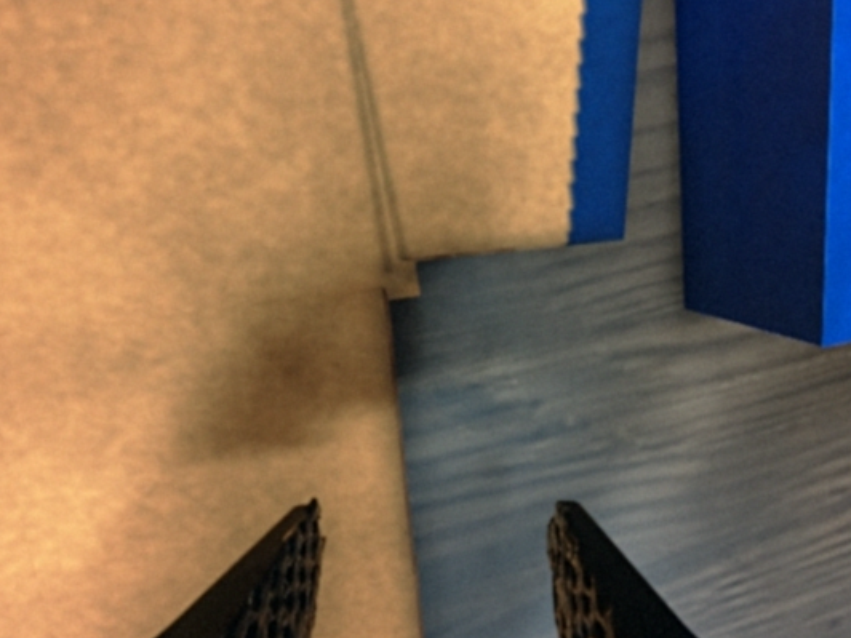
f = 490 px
Do the fingers need to come up or go down in the wrist cam's view to aim at the spot at pixel 306,267?
Up.

tool tip to the spot at pixel 722,117, in tool frame
No need to be exact.
Right by 6 cm, up by 7 cm, forward by 4 cm.

Give the two-axis move, ignoring depth, that centers the gripper on the spot at pixel 224,418. No need to be exact.
Left by 5 cm, up by 1 cm.

